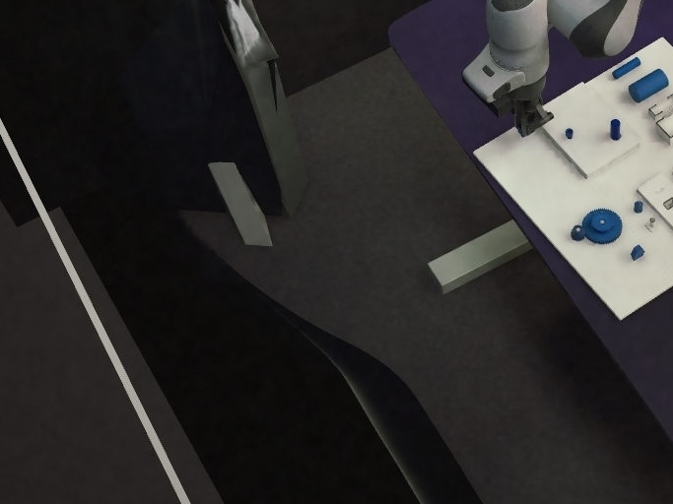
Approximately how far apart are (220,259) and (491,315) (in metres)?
0.62

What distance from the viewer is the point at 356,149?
11.924 feet

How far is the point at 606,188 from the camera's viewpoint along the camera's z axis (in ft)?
8.14

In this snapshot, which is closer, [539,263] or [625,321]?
[625,321]

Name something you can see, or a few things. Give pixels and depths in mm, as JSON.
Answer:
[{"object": "large blue cylinder", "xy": [654, 85], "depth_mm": 2540}]

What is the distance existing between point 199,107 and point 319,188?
0.38 meters

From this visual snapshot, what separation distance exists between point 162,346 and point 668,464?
3.606 ft

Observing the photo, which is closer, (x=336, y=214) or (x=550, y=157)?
(x=550, y=157)

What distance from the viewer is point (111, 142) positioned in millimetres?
3413

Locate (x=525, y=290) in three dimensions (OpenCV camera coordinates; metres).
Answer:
(0.405, 0.083, 3.381)

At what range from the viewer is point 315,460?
324.0 cm

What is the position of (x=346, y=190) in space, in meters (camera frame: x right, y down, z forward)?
(0.022, -0.139, 3.578)

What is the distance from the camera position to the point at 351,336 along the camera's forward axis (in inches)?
133.07

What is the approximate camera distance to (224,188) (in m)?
3.48

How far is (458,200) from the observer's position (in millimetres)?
3524

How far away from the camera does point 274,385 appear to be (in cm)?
334.3

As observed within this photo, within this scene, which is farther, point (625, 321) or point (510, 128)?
point (510, 128)

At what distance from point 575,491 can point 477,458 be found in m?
0.21
